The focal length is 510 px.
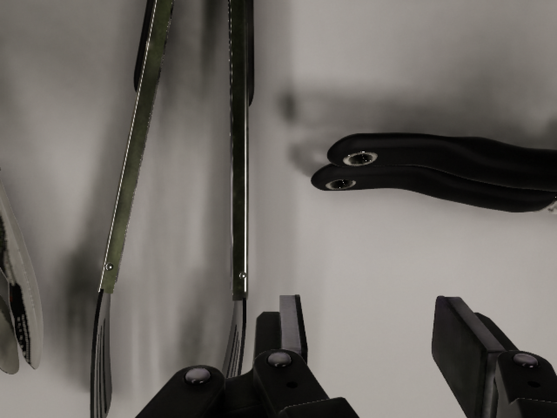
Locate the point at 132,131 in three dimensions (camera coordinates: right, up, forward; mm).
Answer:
(-65, 34, 227)

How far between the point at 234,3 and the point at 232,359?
18.0cm

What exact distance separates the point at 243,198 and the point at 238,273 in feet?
0.125

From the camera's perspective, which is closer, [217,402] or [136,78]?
[217,402]

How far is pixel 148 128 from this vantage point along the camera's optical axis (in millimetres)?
241

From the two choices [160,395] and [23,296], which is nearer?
[160,395]

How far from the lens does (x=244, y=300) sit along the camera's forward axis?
0.837ft

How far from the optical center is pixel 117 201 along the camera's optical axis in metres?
0.234

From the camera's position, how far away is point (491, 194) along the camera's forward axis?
0.265 meters

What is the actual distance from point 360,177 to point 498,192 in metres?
0.075

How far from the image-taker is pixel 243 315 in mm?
250

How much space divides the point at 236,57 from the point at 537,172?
151 mm

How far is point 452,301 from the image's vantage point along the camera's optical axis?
6.10 inches

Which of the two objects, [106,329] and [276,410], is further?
[106,329]

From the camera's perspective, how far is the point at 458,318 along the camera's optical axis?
143 millimetres

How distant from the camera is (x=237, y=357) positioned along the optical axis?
0.872 ft

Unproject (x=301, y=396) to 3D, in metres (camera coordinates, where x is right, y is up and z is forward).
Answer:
(0.005, -0.038, 0.104)

